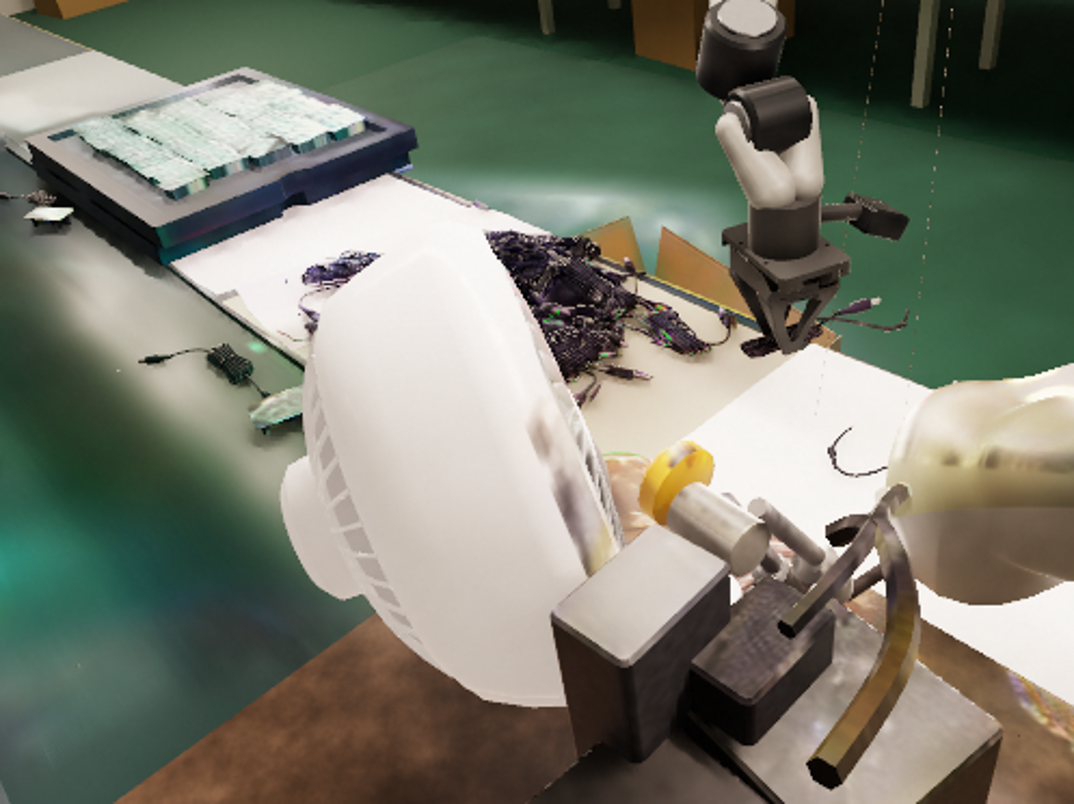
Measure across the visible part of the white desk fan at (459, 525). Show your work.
True span ≈ 22.1 cm
Endpoints: (343, 287), (548, 706)
Span in pixels = √((548 - 343)² + (706 - 287)²) = 466 px
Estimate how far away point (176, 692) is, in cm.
70.8
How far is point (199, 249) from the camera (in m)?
1.30
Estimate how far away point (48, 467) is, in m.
0.96
